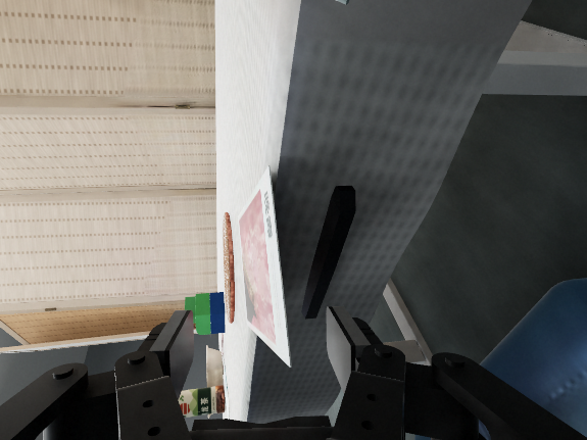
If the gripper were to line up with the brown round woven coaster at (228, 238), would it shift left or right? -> Left.
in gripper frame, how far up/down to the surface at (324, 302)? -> Down by 1.3 in.
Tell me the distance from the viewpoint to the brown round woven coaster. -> 17.4 in.
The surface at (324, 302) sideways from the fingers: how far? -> Right by 2.0 in.
